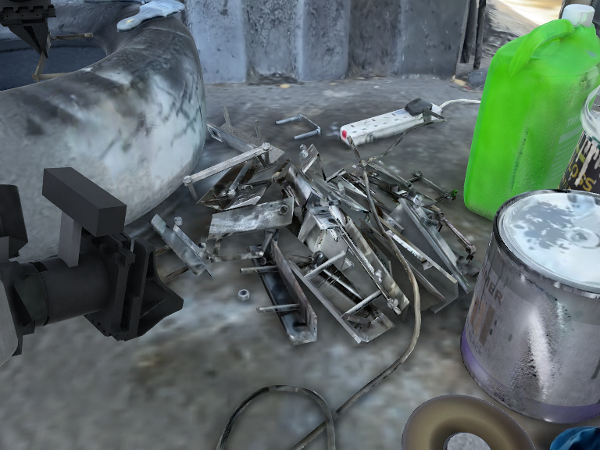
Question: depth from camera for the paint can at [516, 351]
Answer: Close to 51.5 cm.

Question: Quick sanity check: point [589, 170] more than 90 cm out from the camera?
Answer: No.

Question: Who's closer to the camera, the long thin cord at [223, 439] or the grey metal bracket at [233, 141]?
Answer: The long thin cord is closest.

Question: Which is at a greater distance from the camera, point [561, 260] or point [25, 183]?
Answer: Point [25, 183], I'd say.

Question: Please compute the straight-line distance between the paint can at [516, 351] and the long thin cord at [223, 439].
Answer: Around 29.9 cm, point to point.

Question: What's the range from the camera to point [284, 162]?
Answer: I'd estimate 84.7 cm.

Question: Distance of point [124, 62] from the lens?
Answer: Looks like 74.1 cm.

